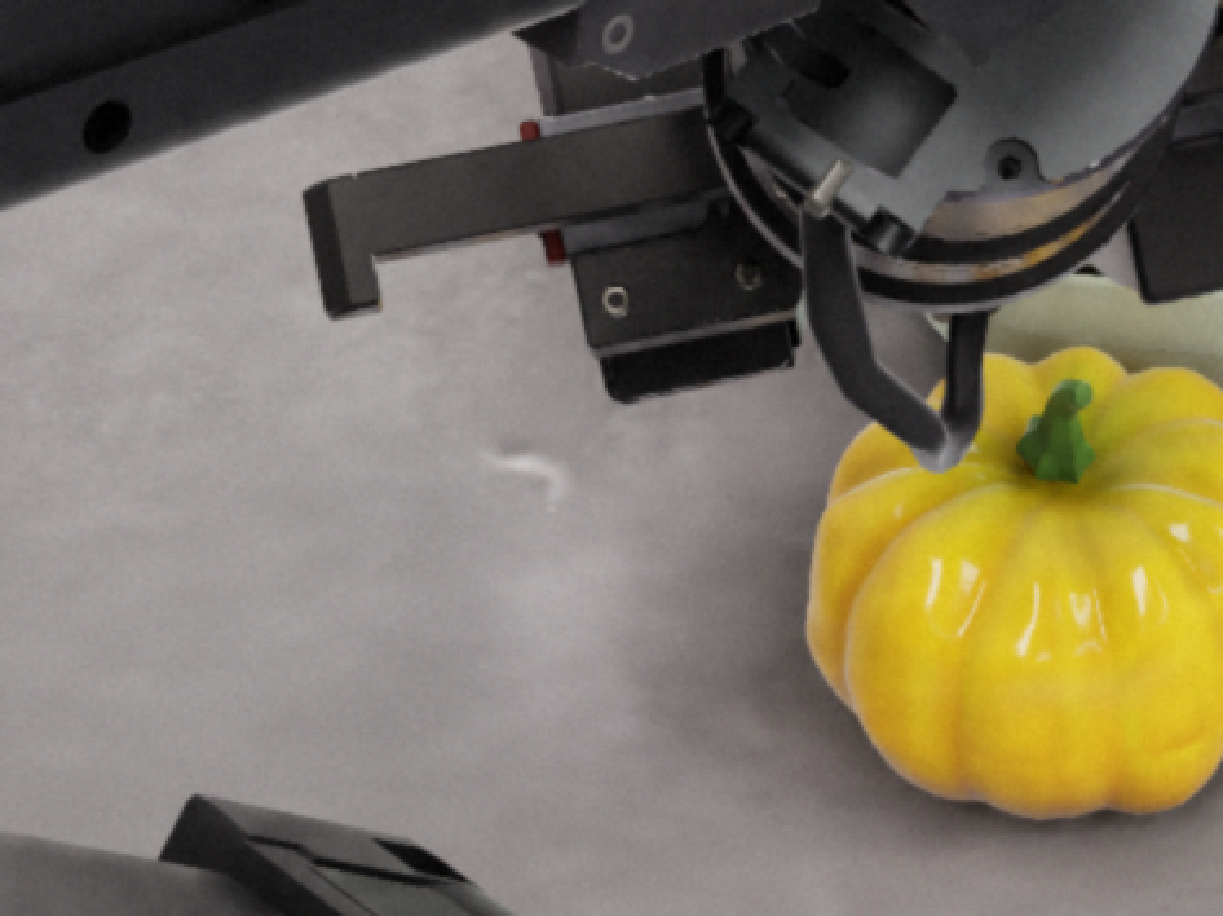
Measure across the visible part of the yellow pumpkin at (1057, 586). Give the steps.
Actual size: about 7.9 cm
Edge pixels: (1007, 812), (1109, 354)
Size in the image = sqrt((1109 - 1007)^2 + (812 - 354)^2) = 469 px
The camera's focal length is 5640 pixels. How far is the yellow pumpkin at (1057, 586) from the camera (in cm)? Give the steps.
Distance from the camera = focal length * actual size / size in the image = 5640 * 7.9 / 469 = 95.0 cm
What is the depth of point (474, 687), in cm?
96.4
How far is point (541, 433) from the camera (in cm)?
100.9
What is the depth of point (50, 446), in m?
1.02
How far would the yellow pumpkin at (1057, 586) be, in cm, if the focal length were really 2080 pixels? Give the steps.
Distance from the camera = focal length * actual size / size in the image = 2080 * 7.9 / 469 = 35.0 cm
